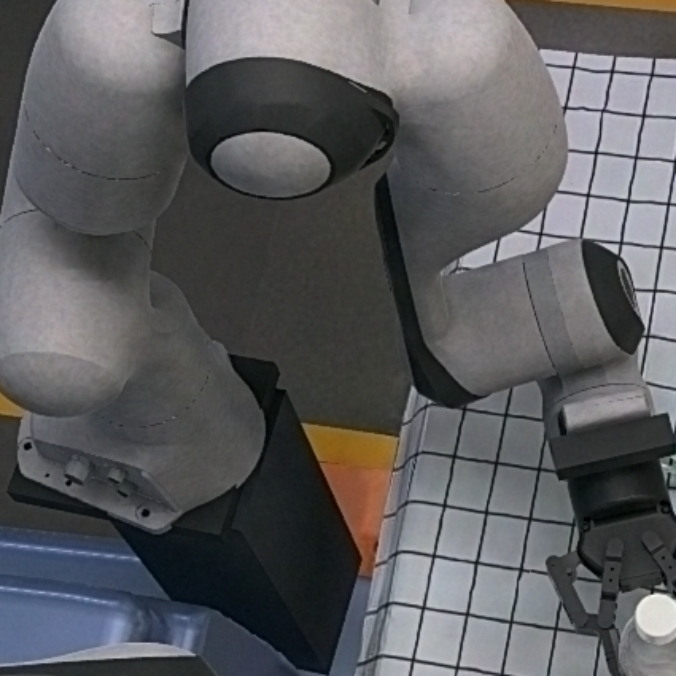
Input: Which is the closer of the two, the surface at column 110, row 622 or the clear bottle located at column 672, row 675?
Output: clear bottle located at column 672, row 675
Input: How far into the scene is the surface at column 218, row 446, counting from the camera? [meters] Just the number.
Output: 1.53
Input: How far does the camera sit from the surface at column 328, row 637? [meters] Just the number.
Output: 1.92
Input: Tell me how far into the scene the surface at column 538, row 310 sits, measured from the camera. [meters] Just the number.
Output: 1.31
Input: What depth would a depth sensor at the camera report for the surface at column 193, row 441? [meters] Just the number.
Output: 1.50
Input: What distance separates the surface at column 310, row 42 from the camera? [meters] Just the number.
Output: 0.99
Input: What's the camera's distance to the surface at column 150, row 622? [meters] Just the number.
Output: 1.54
